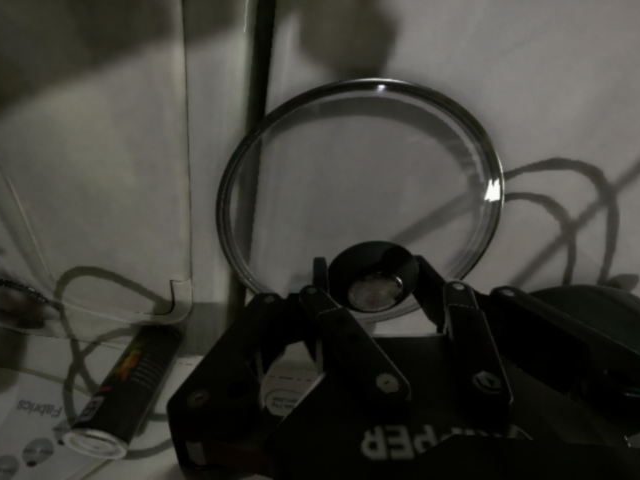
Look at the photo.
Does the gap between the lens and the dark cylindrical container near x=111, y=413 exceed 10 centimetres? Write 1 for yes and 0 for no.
1
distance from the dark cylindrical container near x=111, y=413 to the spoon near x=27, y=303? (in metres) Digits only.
0.129
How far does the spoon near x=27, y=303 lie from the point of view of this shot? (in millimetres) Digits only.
233
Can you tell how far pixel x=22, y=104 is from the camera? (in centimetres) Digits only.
13.8
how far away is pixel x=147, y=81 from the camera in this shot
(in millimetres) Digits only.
135
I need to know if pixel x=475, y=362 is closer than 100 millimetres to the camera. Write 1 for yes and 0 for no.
1
